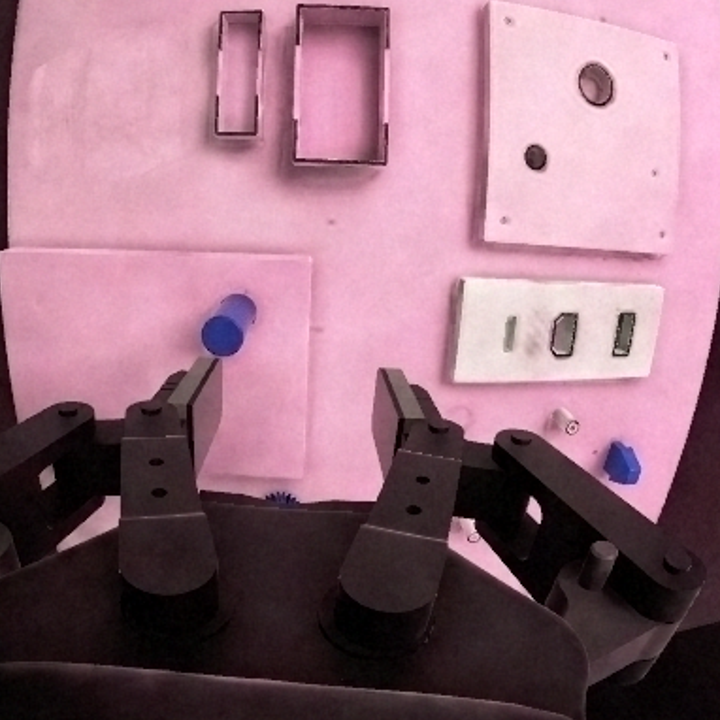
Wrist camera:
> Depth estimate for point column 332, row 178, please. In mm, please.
~202 mm
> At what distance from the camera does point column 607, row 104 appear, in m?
~0.192 m
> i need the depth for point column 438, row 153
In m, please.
~0.202 m
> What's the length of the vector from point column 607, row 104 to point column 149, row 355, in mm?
~240 mm
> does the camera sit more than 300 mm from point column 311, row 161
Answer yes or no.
no
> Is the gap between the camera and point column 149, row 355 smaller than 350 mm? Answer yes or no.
yes
